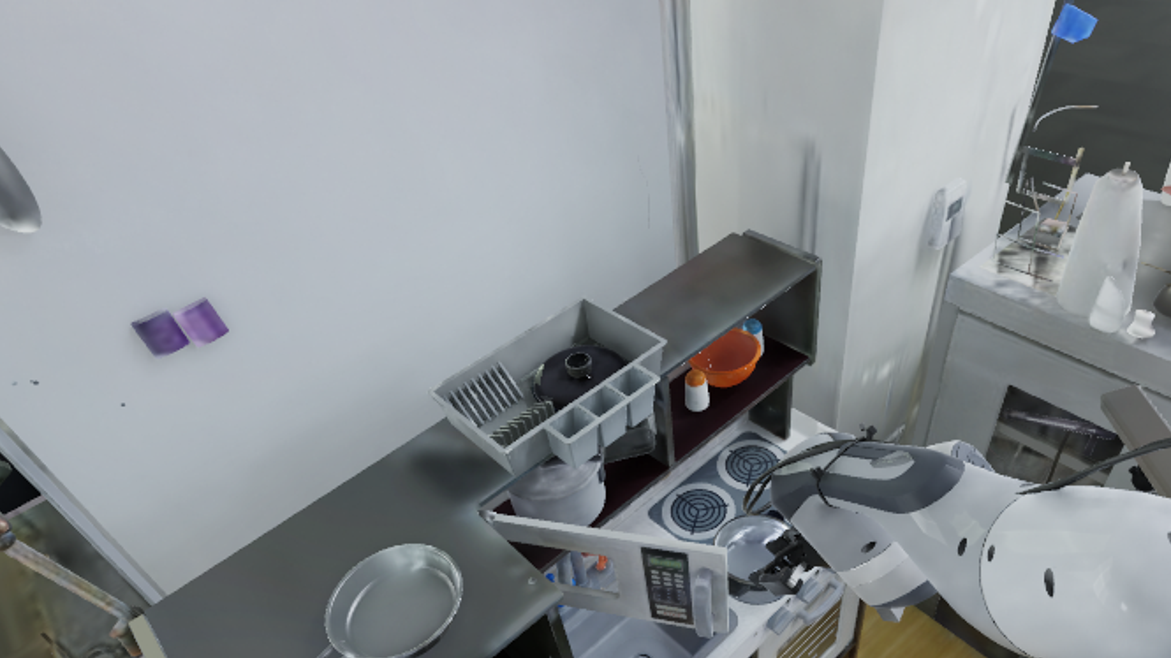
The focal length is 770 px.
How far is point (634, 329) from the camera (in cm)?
90.0
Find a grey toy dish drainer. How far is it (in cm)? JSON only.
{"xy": [471, 407], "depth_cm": 87.7}
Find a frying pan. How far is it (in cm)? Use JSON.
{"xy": [405, 595], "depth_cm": 72.3}
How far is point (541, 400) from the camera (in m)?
0.887
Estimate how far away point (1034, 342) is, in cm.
121.2
